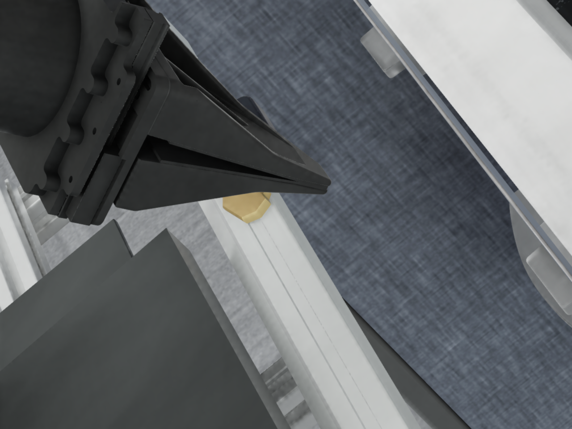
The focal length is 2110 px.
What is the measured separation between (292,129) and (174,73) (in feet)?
1.48

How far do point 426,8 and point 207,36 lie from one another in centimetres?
29.9

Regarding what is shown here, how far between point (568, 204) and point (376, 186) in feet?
1.59

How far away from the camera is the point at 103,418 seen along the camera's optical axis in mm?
762

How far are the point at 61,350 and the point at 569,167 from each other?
20.8 centimetres

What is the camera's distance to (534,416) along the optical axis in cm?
134.0

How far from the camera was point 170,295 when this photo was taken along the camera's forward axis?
782 mm

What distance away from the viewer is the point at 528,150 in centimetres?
74.8

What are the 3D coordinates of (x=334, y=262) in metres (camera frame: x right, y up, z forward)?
(0.028, -0.028, 1.222)

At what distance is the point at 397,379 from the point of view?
128.3 cm

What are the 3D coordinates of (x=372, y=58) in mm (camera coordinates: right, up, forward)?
(47, 85, 1156)

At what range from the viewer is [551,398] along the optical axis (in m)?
1.34

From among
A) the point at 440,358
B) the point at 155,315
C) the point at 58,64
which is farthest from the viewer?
the point at 440,358

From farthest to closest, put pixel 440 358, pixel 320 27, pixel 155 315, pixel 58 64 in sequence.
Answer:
pixel 440 358, pixel 320 27, pixel 155 315, pixel 58 64

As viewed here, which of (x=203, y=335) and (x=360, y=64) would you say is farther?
(x=360, y=64)

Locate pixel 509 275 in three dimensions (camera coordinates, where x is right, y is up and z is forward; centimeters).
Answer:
(13.4, -3.6, 127.0)

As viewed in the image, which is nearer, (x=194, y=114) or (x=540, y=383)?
(x=194, y=114)

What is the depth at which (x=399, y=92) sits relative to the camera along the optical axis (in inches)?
46.20

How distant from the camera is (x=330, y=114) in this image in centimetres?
116.7

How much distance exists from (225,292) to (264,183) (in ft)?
3.66

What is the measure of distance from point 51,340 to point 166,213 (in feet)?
3.84

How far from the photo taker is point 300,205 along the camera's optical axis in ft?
3.91

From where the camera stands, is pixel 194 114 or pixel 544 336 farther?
pixel 544 336
